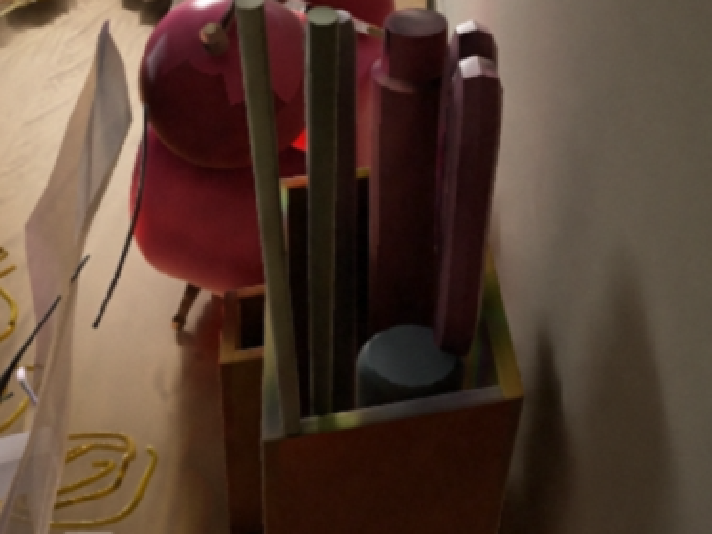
Operator: Is the camera more than 9.1 inches away from the long thin stick at (280, 303)?
A) Yes B) No
Robot: B)
Operator: Is the camera more than 10 inches away from the point at (410, 104)?
A) No B) Yes
Robot: A)
Operator: Is the camera more than 3 inches away from the slender maroon rod at (464, 247)?
A) No B) Yes
Robot: B)
Operator: Is the camera more than 4 inches away from the point at (217, 56)?
A) Yes B) No
Robot: A)
Operator: Is the camera more than 3 inches away from the point at (333, 69)?
A) No B) Yes
Robot: B)
Operator: Is the camera more than 3 inches away from the point at (647, 504)?
A) Yes B) No
Robot: A)
